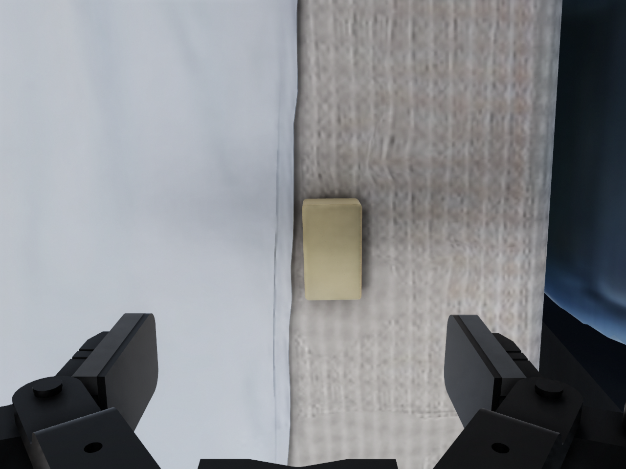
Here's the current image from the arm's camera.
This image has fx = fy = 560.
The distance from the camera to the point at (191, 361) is 26.1 cm.
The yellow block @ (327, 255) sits 23.5 cm from the camera.
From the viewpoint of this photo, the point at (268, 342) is 25.6 cm away.
